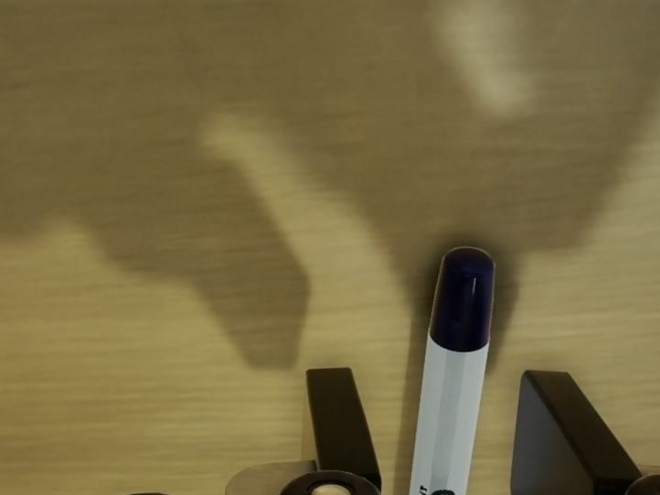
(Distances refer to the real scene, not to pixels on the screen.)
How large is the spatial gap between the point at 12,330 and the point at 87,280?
1.6 cm

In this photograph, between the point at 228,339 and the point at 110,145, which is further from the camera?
the point at 228,339

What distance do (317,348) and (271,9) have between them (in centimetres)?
5.9

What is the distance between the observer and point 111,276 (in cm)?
17.4

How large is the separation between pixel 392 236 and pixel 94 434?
0.063m

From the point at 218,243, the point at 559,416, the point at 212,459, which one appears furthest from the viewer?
the point at 212,459

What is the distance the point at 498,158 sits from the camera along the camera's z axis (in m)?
0.168

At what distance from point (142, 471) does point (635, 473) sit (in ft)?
0.304

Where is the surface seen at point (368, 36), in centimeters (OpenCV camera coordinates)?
(0.5, -2.9, 15.6)

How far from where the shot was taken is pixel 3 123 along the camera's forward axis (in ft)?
0.523

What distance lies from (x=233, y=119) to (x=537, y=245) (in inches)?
2.05

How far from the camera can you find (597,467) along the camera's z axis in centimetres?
13.9

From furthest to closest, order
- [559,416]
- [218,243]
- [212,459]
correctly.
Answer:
1. [212,459]
2. [218,243]
3. [559,416]

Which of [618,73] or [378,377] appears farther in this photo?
[378,377]

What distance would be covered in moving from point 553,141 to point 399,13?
3.1cm

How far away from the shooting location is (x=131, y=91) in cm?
15.8

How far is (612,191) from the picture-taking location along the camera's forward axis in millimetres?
172

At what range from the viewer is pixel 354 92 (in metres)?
0.160

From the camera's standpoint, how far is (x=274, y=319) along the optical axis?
0.181 m

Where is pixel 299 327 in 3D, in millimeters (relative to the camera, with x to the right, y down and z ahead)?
(-5, 13, 182)

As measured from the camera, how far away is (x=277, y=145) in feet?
0.538

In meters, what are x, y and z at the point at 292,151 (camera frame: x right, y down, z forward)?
(-0.006, -0.014, 0.165)

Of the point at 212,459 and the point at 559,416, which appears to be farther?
the point at 212,459
